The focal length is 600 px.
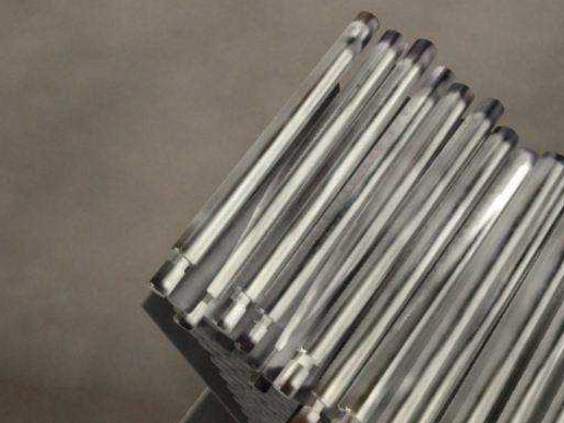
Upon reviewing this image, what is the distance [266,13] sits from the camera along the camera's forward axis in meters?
1.988

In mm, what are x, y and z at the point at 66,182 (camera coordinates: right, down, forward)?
(-623, -83, 1708)

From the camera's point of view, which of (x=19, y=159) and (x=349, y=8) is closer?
(x=19, y=159)

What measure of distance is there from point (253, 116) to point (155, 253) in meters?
0.505

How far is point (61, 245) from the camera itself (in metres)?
1.592

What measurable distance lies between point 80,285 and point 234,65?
2.703 ft

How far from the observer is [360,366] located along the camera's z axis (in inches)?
9.54

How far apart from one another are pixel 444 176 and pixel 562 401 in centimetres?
10.2

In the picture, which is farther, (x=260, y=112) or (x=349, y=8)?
(x=349, y=8)

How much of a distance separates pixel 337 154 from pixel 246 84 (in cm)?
160.4

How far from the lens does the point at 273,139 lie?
0.859 feet

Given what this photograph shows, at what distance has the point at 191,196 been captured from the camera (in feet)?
5.331

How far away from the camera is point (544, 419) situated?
0.736 feet

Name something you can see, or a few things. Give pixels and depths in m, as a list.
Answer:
- metal rods (273,142): 0.261 m
- shiny rod (358,343): 0.241 m

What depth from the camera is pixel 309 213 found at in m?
0.259

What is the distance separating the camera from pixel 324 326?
0.789 ft

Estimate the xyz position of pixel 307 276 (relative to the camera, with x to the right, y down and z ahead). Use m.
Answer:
(0.011, 0.027, 0.254)

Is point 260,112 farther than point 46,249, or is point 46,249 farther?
point 260,112
